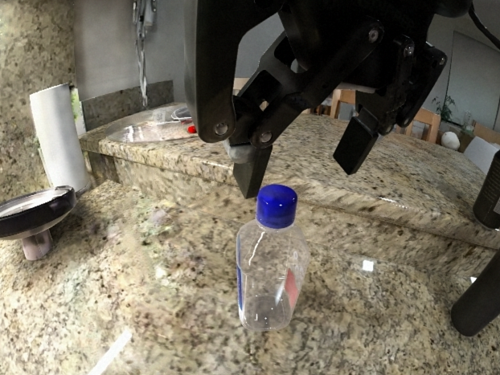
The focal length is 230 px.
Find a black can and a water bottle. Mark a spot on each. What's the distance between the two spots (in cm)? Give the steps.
Black can: at (486, 208), depth ≈ 21.6 cm
Water bottle: at (271, 294), depth ≈ 18.7 cm
Offset in the image plane ≈ 34.1 cm
Depth offset = 21.6 − 18.7 = 2.9 cm
Distance = √(offset in the image plane² + depth offset²) = √(34.1² + 2.9²) = 34.2 cm
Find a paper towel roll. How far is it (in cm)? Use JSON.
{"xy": [63, 144], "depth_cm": 38.8}
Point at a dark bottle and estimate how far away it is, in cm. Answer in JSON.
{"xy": [487, 295], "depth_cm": 16.0}
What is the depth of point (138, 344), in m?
0.206
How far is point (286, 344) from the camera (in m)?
0.225
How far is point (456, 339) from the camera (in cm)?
18.8
